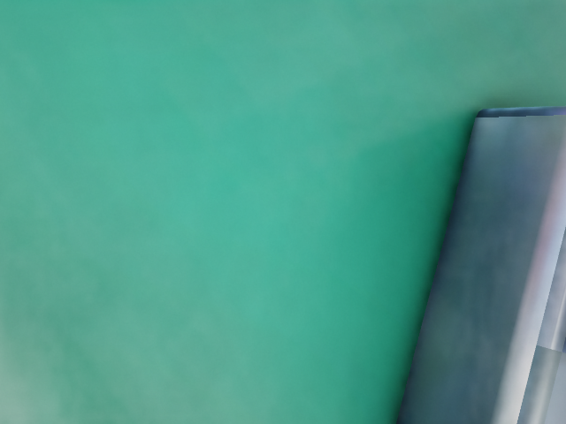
Along the viewing direction, how far away is the spot at x=479, y=384 in cm? Reply in plain English. 18.8 cm.
Depth to the spot at x=342, y=370, please. [cm] Reply in plain English. About 20.0 cm.
How far would I have to move to get from the spot at x=61, y=323 to the spot at x=394, y=162 in a straight line in cm? Reply in plain English. Somewhere around 9.4 cm.
